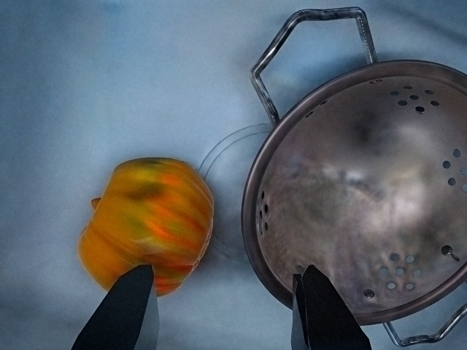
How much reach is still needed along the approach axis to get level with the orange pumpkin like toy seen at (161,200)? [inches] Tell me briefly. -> That'd be 0.7 inches.
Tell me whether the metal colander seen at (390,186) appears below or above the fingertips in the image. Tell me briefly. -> The metal colander seen at (390,186) appears above the fingertips in the image.
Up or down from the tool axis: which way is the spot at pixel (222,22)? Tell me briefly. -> Go up.
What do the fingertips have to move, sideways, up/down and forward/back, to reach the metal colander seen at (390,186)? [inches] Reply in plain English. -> 2.7 inches to the right, 0.7 inches up and 1.8 inches forward from the fingertips.
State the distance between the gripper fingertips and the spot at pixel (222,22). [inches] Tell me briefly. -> I estimate 3.9 inches.
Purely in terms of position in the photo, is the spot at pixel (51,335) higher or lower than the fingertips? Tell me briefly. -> The spot at pixel (51,335) is lower in the photo.
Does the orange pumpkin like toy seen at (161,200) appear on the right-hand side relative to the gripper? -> No
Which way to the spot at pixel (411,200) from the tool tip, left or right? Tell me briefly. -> From what I can see, right.
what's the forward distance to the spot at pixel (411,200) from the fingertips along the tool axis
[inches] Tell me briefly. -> I'd say 1.6 inches.
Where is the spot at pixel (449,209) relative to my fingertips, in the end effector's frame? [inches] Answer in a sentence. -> It's 3.6 inches to the right, 0.6 inches up and 1.3 inches forward.
